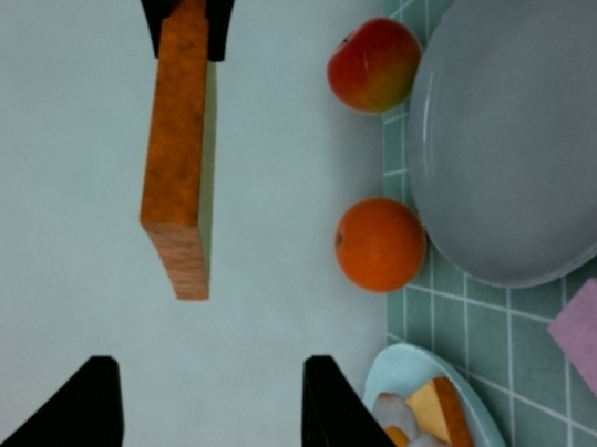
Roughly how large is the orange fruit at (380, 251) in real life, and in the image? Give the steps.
Real size ~ 7.2 cm
Edge pixels: (380, 196), (380, 293)
Size in the image = 293 - 196 = 97 px
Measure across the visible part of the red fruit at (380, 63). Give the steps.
Real size ~ 7.2 cm
Edge pixels: (341, 103), (412, 32)
Size in the image = sqrt((412 - 341)**2 + (103 - 32)**2) = 100 px
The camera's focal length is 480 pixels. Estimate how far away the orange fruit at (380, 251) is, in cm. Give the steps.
Depth = focal length * real size / size in the image = 480 * 7.2 / 97 = 35.6 cm
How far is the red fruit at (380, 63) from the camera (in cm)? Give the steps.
Depth = focal length * real size / size in the image = 480 * 7.2 / 100 = 34.6 cm
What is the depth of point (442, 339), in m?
0.346
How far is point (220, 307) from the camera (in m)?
0.405
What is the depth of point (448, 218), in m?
0.326
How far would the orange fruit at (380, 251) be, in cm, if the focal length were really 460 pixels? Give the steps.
Depth = focal length * real size / size in the image = 460 * 7.2 / 97 = 34.1 cm
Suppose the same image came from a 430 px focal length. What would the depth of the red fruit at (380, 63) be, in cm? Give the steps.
Depth = focal length * real size / size in the image = 430 * 7.2 / 100 = 31.0 cm
